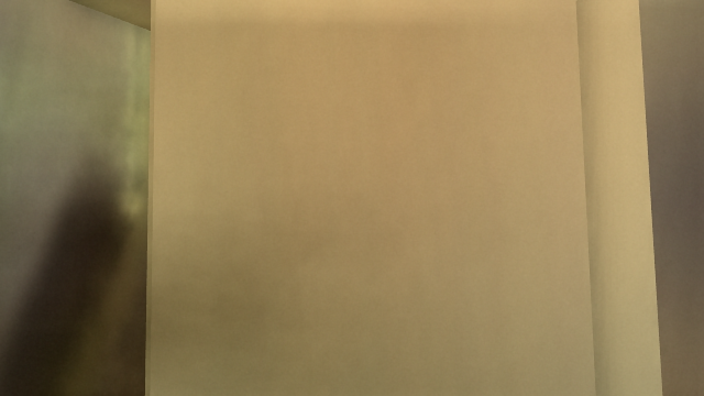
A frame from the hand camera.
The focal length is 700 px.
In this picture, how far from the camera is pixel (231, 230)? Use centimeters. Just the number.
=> 7.3
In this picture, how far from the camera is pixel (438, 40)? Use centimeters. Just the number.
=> 7.5
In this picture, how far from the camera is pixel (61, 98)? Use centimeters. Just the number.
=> 33.9
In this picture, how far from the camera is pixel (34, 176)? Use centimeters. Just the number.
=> 32.3
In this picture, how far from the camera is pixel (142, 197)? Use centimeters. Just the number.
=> 37.9
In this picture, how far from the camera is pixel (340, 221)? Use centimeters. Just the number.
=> 7.3
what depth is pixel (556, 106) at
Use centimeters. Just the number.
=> 7.3
